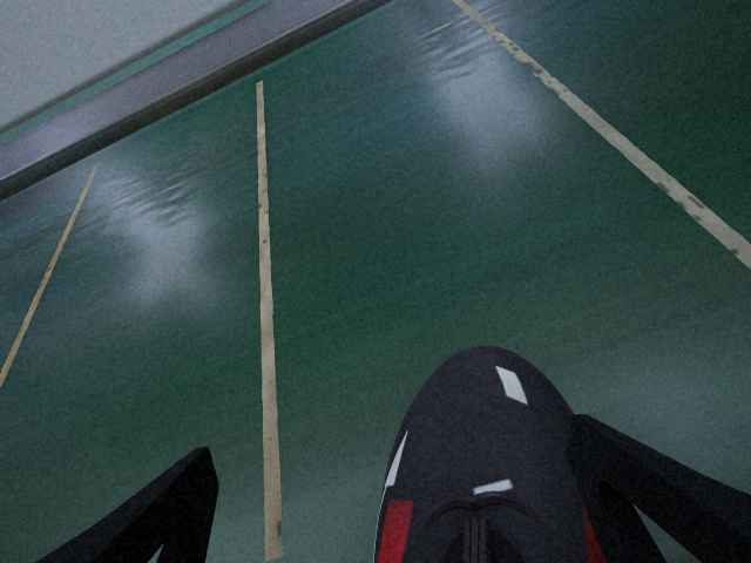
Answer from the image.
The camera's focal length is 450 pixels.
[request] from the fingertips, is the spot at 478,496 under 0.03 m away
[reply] No.
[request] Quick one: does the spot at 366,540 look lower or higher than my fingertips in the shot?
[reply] Lower.
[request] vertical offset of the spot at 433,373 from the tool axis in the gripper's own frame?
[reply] Down 0.034 m.
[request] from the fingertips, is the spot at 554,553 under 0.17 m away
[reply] Yes.
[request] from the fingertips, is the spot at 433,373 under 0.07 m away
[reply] No.
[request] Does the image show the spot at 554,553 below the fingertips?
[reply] Yes.
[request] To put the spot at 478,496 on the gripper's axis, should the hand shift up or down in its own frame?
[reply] Down.
